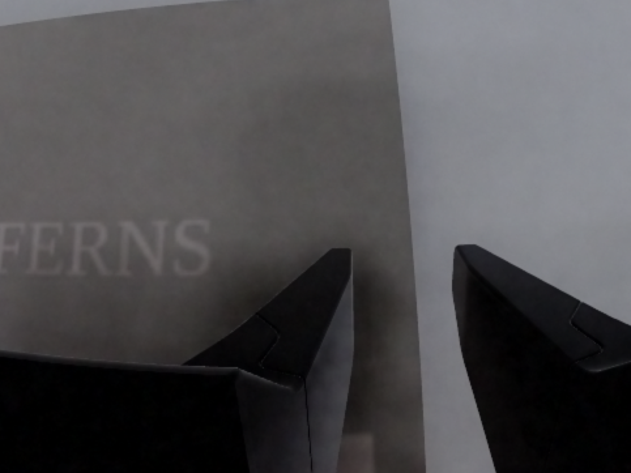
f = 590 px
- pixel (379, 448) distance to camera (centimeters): 11.8
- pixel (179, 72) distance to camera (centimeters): 14.2
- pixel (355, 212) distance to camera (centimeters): 13.1
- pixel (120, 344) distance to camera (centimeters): 12.6
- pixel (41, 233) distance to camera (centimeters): 13.3
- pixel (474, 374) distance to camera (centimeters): 9.6
